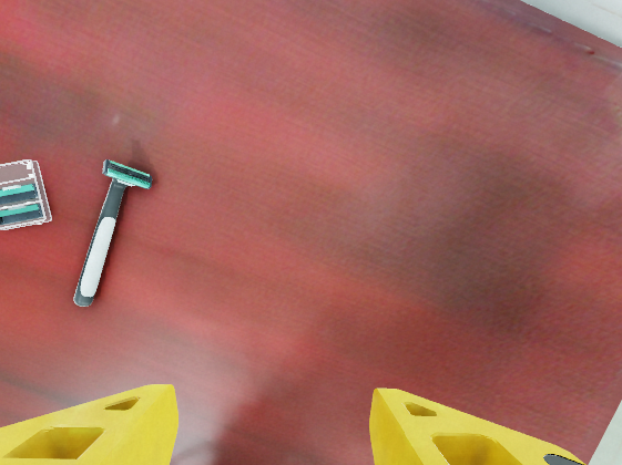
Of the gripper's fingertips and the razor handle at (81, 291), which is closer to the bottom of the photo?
The gripper's fingertips are closer to the bottom edge than the razor handle at (81, 291).
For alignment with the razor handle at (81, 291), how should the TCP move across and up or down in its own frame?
Move 169 millimetres to the left and 96 millimetres down.
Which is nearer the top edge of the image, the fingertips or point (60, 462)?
The fingertips are closer to the top edge than point (60, 462).
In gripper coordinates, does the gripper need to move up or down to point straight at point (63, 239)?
In the gripper frame, the vertical direction toward point (63, 239) is down.
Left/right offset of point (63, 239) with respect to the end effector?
About 190 millimetres to the left.
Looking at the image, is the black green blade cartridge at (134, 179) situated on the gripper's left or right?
Left!
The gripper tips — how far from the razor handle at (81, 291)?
287 millimetres away.
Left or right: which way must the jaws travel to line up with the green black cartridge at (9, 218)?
From what I can see, left.
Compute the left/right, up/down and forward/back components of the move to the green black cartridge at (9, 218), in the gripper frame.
The fingertips will meet the green black cartridge at (9, 218) after a gripper-frame move of 230 millimetres to the left, 44 millimetres down and 241 millimetres forward.
